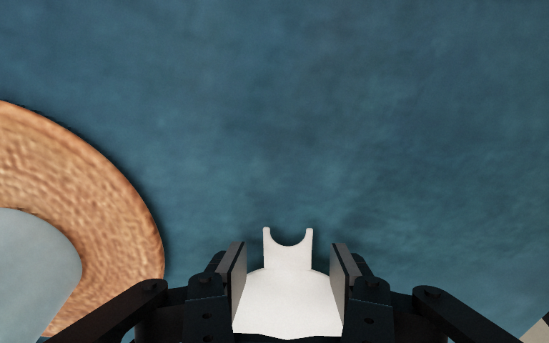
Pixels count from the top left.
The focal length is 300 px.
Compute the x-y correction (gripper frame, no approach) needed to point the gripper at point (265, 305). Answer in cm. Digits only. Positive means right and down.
(-1.3, 3.4)
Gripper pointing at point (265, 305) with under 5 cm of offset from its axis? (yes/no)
yes
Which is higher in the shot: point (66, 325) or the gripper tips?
the gripper tips
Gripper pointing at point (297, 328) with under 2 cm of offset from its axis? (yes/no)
no
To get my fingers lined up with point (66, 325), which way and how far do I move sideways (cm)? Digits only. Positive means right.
-13.9
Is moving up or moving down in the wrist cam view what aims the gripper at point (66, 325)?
down
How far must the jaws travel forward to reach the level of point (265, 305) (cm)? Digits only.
1.8
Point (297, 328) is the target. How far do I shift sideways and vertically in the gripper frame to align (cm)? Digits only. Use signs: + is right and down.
(0.6, 5.2)
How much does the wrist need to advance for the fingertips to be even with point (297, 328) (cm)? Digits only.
2.4
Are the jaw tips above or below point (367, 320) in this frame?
above
